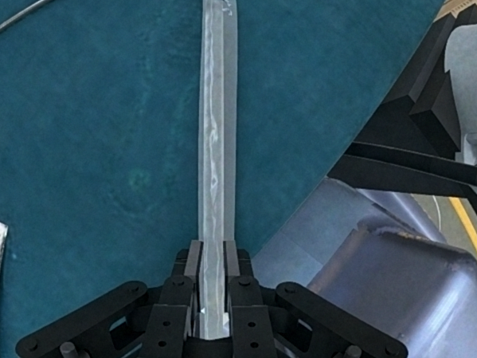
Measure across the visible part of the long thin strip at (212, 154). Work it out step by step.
True span: about 2.0 cm
Endpoints: (198, 155), (235, 154)
Span in pixels = sqrt((235 - 198)^2 + (155 - 154)^2) = 37 px
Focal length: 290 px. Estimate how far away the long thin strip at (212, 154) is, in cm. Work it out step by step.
Depth = focal length * true span / span in pixels = 290 * 2.0 / 37 = 15.7 cm
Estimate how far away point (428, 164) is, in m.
0.155
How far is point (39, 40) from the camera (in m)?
0.171
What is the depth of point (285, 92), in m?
0.185
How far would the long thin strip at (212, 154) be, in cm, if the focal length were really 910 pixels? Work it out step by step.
Depth = focal length * true span / span in pixels = 910 * 2.0 / 37 = 49.2 cm
